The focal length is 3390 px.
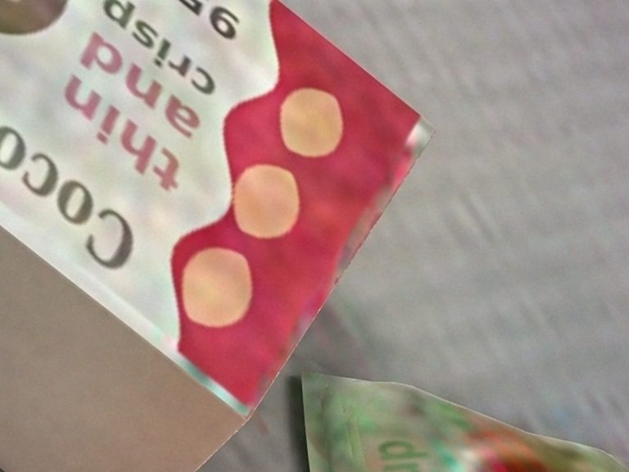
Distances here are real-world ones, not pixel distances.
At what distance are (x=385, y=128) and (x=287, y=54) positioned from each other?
2.4 centimetres

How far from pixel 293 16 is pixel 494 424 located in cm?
9.2

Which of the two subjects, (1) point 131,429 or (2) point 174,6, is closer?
(1) point 131,429

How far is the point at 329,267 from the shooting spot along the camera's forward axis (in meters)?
0.628

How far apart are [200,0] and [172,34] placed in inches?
0.52

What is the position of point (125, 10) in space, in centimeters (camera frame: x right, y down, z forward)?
(-3.5, -4.2, 63.7)

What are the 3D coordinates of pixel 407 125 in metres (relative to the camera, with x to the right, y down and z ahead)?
(0.018, -0.022, 0.664)

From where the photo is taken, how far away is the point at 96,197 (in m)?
0.604

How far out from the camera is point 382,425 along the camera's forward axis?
26.10 inches

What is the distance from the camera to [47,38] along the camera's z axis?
62.0 cm

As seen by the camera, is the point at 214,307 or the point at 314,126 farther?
the point at 314,126

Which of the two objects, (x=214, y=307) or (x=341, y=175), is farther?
(x=341, y=175)

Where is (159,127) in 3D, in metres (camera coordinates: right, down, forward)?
(-0.029, -0.020, 0.624)

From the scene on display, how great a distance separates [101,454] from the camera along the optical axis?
24.07 inches

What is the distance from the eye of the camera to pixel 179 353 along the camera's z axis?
59.3 cm

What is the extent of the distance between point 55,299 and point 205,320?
0.028m

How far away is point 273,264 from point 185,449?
0.040 meters

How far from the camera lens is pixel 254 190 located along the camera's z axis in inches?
24.74

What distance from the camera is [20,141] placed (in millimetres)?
601

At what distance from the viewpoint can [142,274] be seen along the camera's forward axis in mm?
599
